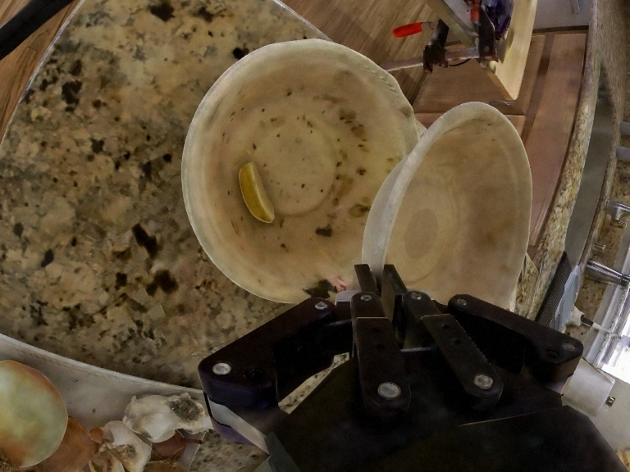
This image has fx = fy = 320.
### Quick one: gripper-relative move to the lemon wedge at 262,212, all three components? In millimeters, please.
Approximately 75 millimeters left, 16 millimeters up and 102 millimeters forward.

